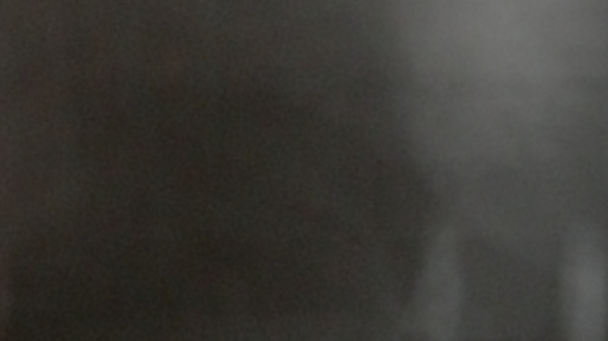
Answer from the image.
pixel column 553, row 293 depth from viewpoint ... 14 centimetres.
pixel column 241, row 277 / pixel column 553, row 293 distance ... 4 centimetres.
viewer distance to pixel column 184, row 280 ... 14 centimetres.
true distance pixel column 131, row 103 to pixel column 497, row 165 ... 4 centimetres.
